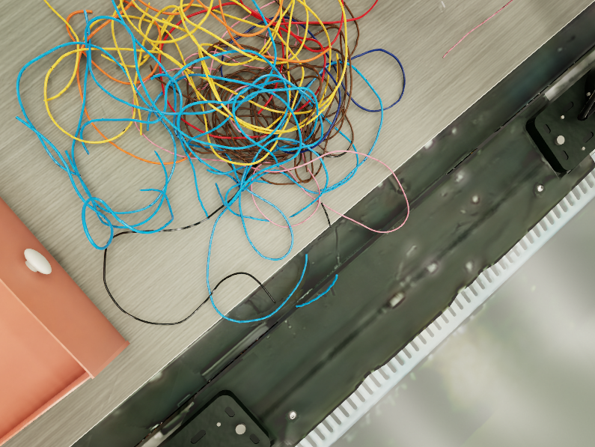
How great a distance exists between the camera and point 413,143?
0.32m

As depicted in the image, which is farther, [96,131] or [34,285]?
[96,131]

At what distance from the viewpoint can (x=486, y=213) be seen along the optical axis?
1.075 ft

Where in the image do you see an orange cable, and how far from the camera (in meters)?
[229, 28], 0.245 meters

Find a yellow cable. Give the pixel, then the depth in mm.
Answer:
(156,42), 241 mm

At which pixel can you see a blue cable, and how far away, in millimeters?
(224, 147), 247 millimeters

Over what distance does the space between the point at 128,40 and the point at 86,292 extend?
0.747 feet

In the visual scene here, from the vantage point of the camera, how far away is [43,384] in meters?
0.22

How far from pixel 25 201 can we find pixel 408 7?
1.340ft

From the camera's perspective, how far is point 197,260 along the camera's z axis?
0.26 m

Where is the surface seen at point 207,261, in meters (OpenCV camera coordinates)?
(-0.084, 0.037, 0.261)

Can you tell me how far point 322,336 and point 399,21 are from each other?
1.071 feet

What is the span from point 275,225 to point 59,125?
20.9cm

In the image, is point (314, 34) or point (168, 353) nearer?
point (168, 353)

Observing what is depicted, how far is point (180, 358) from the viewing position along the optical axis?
0.864ft

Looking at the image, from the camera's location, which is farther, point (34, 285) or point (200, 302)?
point (200, 302)

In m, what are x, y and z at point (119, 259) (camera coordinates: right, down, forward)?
(-0.161, 0.033, 0.248)

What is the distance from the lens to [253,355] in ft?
0.87

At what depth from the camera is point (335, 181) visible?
0.974 feet

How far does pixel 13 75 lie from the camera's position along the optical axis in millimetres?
242
